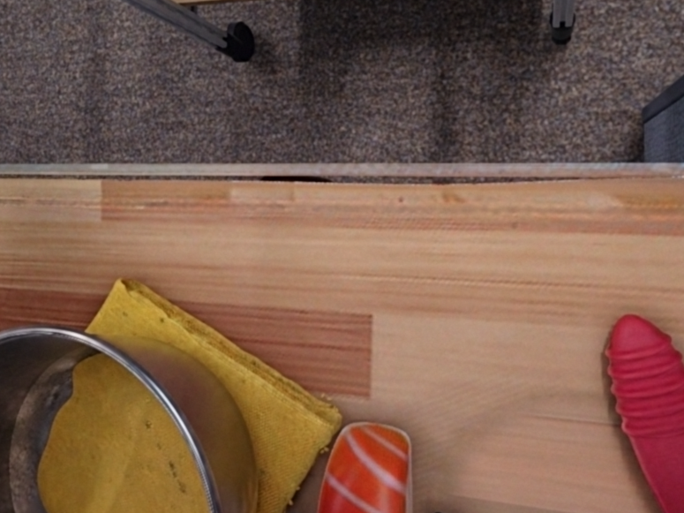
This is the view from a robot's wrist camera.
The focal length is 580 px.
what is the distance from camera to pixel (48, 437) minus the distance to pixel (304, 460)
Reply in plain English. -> In this image, pixel (48, 437) is behind pixel (304, 460) by roughly 3.6 cm.
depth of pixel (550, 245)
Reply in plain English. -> From the viewpoint of this photo, pixel (550, 245) is 18.3 cm away.
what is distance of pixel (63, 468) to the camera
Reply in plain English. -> Measured from the camera, pixel (63, 468) is 23.9 cm away.
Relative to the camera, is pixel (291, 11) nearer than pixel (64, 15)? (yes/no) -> Yes
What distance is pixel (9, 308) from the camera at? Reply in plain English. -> The camera is separated from pixel (9, 308) by 26.0 cm.
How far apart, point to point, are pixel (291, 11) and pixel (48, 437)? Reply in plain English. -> Pixel (291, 11) and pixel (48, 437) sit about 67.1 cm from each other.
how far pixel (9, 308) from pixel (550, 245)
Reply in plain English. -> The straight-line distance between pixel (9, 308) and pixel (550, 245) is 22.3 cm.
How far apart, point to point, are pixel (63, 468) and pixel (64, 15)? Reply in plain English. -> Taking depth into account, pixel (63, 468) and pixel (64, 15) are 86.7 cm apart.
